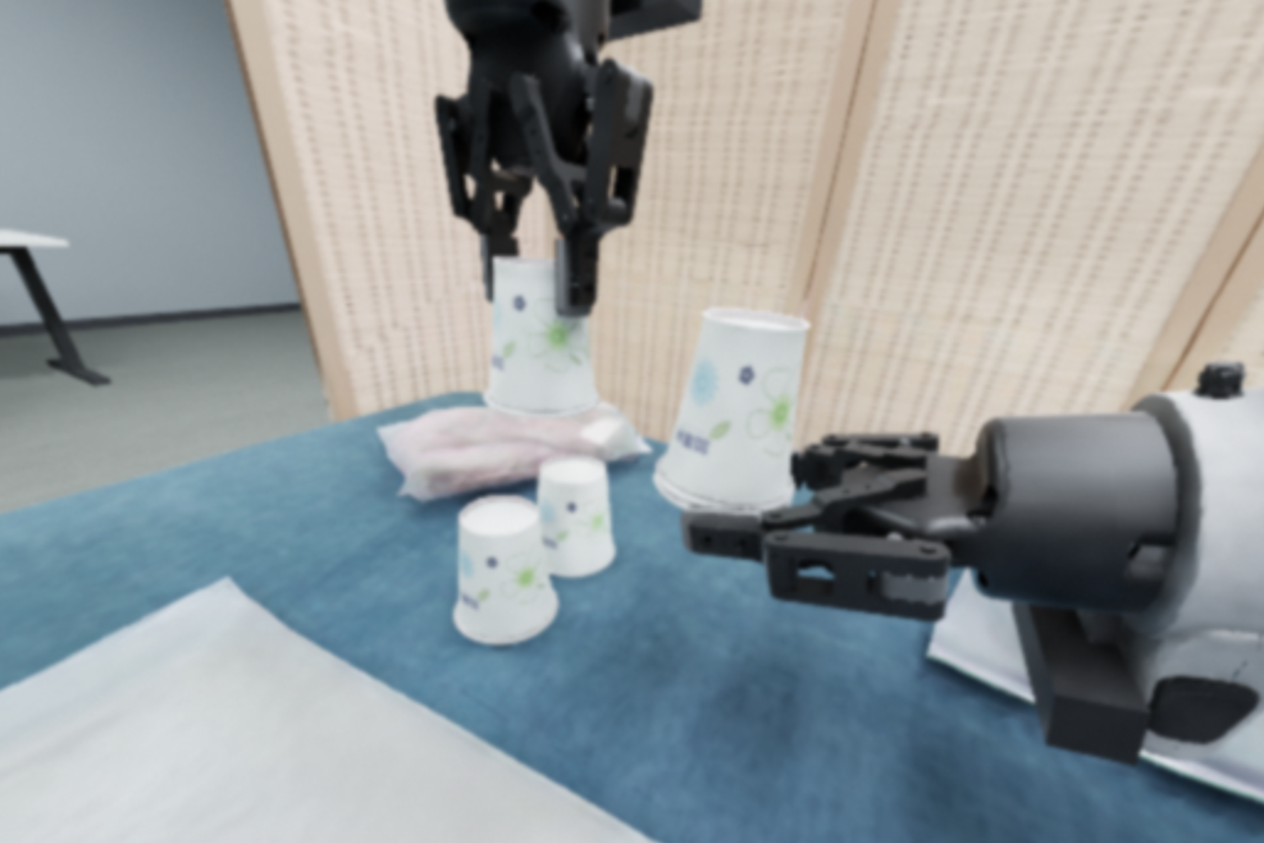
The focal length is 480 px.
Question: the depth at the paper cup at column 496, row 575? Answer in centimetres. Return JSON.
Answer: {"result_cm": 30.2}

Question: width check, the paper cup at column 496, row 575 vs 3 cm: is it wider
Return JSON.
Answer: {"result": true}

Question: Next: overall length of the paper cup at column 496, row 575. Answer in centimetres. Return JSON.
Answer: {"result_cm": 10.0}

